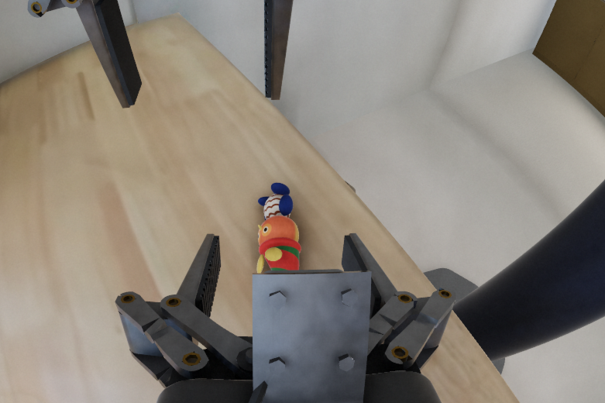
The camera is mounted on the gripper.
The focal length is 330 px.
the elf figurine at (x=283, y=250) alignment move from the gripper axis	Right: 0.003 m; down: 0.019 m
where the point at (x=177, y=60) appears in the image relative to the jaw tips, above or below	Above
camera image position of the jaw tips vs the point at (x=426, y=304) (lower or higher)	Higher
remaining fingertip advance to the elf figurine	0.023 m
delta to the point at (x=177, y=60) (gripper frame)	Left: 0.131 m; up: 0.131 m; forward: 0.281 m
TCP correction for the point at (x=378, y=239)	Right: 0.086 m; down: 0.030 m
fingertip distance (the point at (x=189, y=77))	0.284 m
